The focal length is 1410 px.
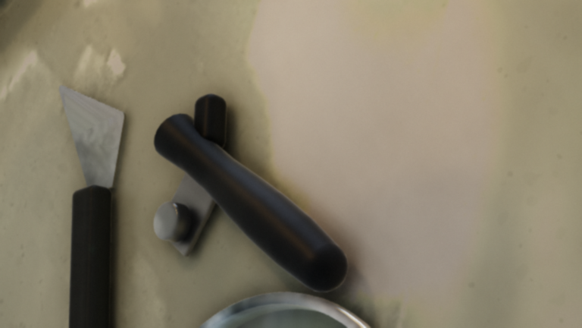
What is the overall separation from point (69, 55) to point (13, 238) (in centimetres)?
10.2

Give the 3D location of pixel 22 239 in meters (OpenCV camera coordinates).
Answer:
(-0.142, 0.040, 0.745)

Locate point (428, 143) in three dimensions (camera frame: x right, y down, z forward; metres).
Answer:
(0.055, -0.008, 0.561)

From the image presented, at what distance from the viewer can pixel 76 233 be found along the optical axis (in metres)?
0.688

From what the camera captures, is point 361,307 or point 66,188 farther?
point 66,188

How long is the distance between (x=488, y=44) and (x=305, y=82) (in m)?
0.098

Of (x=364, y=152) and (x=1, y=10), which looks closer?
(x=364, y=152)

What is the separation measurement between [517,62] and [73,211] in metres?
0.255

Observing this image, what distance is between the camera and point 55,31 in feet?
2.505

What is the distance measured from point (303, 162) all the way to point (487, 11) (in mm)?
108

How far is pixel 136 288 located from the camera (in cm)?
67.0

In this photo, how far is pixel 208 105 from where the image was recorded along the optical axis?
0.639 m

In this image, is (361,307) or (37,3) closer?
(361,307)

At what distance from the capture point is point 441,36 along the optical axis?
0.567m

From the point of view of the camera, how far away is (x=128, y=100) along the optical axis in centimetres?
70.5

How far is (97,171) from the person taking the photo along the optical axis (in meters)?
0.707

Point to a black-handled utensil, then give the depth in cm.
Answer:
(182, 133), 63.7 cm

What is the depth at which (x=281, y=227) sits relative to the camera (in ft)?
1.888

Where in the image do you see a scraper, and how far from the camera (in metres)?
(85, 304), 0.672 metres
